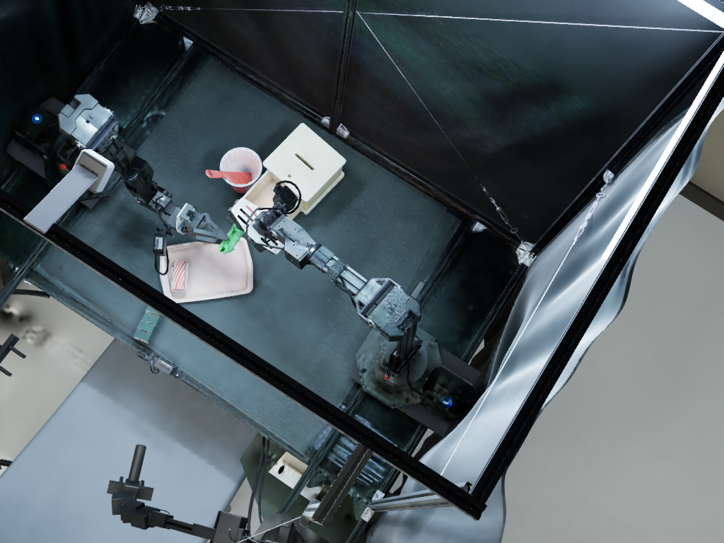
The distance from the red utensil at pixel (240,179) to pixel (444,409) is 0.76 m.
Pixel (64,300) has a depth from the camera of 2.43 m.
In camera coordinates, pixel (617,285) has a depth of 1.25 m.
The red utensil at pixel (240,179) is at a depth of 2.47 m.
